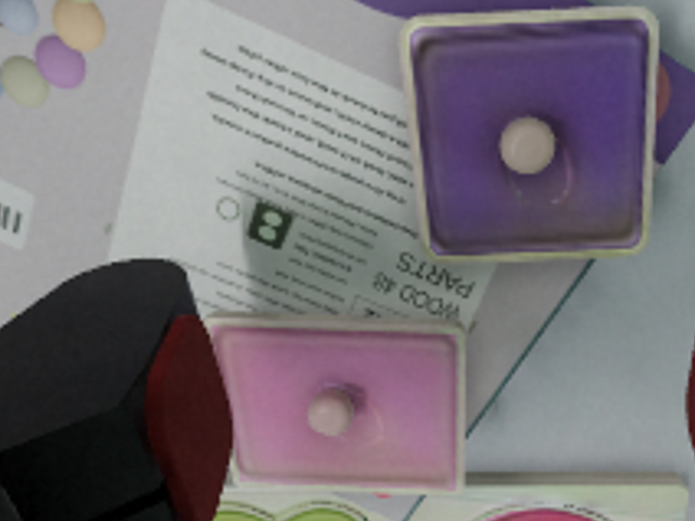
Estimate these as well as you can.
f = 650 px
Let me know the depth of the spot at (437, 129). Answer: 6.2 inches.
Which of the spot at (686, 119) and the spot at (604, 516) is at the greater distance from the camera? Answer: The spot at (604, 516).
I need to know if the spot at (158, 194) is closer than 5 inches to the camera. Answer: No.
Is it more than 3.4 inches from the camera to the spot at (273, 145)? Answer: Yes.
